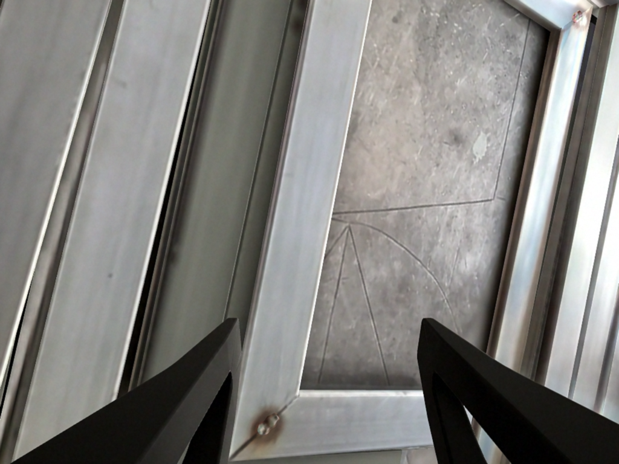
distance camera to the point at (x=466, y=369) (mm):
87
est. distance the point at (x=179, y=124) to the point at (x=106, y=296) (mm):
94
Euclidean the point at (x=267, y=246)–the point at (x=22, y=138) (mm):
129
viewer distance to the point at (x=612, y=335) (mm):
433
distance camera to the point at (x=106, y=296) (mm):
216
